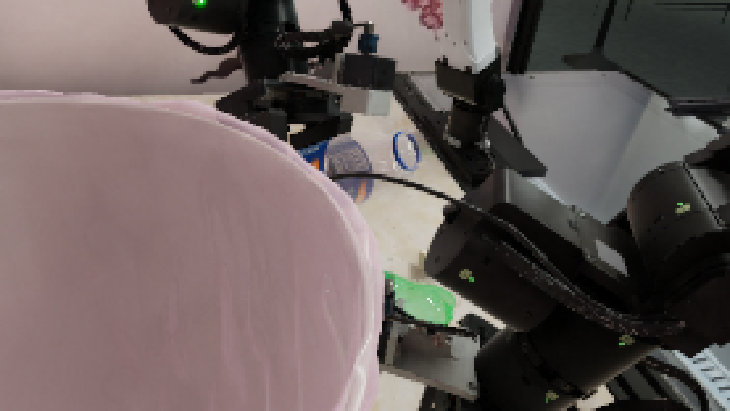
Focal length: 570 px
Is it point (388, 30) or point (412, 196) that's farther from the camera?
Answer:
Point (388, 30).
Determine the additional camera distance of point (515, 383) over point (689, 320). Give it in cm.
Answer:
Approximately 7.7 cm.
Estimate the extra distance from the camera to point (69, 38) compared with point (365, 88). Give it in cm.
Answer:
Approximately 51.7 cm.
How far does point (256, 32) lie from the point of view of this shot? Give it in cm.
Answer:
Approximately 46.8 cm.
